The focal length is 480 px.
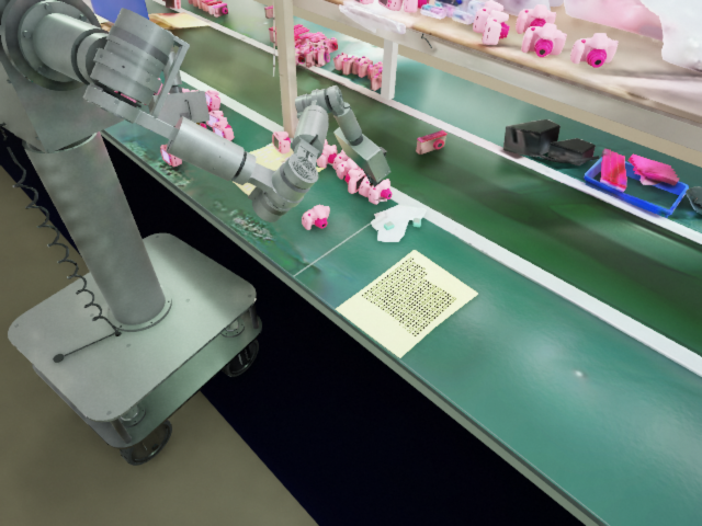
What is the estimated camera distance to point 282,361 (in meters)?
1.863

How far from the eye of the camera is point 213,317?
1478 millimetres

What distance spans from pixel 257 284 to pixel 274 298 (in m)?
0.122

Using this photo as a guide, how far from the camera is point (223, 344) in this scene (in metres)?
1.599

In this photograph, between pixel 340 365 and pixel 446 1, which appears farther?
pixel 340 365

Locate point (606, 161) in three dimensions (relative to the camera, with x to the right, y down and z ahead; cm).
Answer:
(80.5, -32.0, 150.3)

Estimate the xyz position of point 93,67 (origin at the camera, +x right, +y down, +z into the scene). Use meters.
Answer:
(-0.402, -0.306, 0.745)

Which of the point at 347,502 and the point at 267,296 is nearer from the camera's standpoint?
the point at 347,502

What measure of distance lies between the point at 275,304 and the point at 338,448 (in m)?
0.700

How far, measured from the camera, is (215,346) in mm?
1592

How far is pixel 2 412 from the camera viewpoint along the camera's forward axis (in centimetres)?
169.9

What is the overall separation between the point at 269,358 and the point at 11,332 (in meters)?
0.842

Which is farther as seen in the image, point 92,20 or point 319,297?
point 319,297

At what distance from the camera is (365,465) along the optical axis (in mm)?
1579

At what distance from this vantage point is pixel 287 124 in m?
1.574

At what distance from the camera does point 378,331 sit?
1.029 meters

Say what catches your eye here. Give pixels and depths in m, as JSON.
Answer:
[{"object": "yellow sheet", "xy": [414, 302], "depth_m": 1.087}]

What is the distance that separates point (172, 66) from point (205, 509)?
130.8 centimetres
